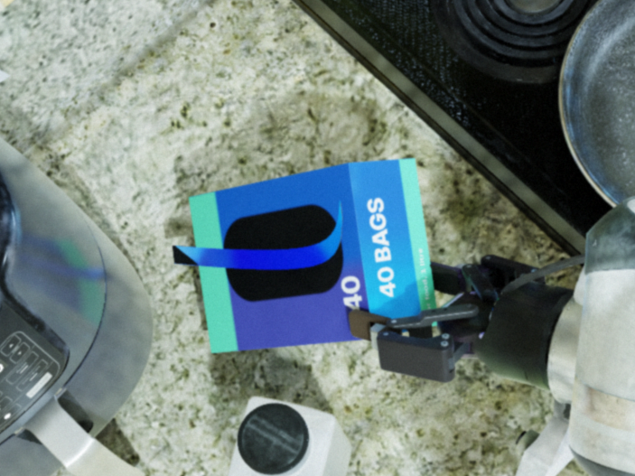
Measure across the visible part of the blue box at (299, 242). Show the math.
Physical span ≈ 13.5 cm
Endpoints: (289, 175), (314, 344)
Span in pixels = √((314 - 289)² + (344 - 175)²) = 171 px
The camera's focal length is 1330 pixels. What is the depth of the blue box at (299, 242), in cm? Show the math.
Depth = focal length · physical span / span in pixels = 1330 · 13.5 / 171 = 105.0 cm
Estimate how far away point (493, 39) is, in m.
1.250
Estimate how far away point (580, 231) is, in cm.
113.8
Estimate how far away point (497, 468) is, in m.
1.136
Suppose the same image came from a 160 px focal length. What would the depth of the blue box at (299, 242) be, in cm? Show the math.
Depth = focal length · physical span / span in pixels = 160 · 13.5 / 171 = 12.6 cm
